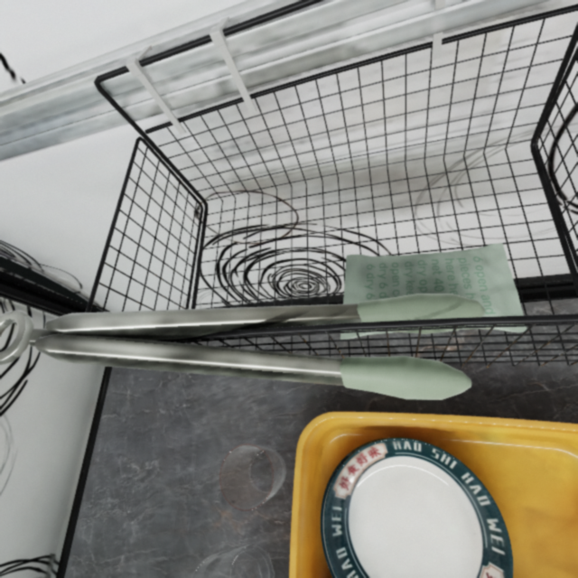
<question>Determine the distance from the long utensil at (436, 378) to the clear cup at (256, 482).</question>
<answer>approximately 16.7 inches</answer>
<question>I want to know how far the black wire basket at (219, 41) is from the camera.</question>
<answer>approximately 6.8 inches</answer>
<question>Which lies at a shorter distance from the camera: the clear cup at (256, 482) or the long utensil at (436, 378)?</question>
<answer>the long utensil</answer>
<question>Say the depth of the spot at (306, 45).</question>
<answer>approximately 7.3 inches</answer>
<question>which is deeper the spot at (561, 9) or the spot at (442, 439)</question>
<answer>the spot at (442, 439)</answer>
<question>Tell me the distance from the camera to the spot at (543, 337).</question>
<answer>approximately 17.7 inches</answer>
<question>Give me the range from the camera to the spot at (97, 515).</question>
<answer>approximately 21.3 inches</answer>
